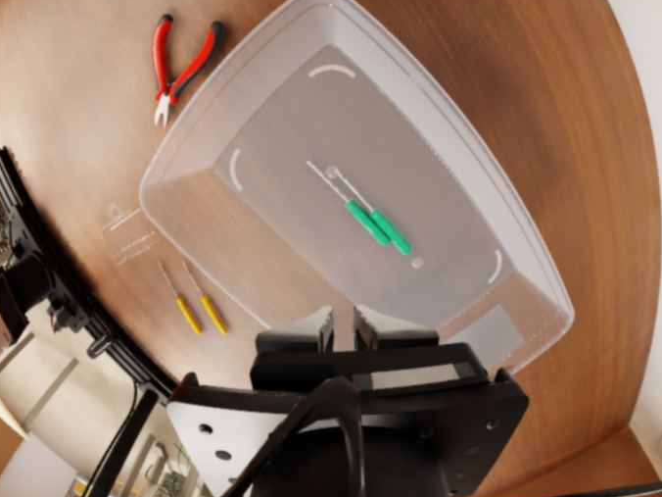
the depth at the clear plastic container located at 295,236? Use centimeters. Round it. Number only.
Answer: 29
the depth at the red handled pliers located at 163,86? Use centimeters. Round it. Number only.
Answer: 23
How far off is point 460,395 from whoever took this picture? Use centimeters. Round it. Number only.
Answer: 7
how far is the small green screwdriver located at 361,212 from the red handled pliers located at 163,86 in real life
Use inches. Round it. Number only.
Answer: 9
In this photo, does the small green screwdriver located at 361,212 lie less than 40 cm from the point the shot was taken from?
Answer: Yes.
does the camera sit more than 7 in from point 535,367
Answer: Yes.
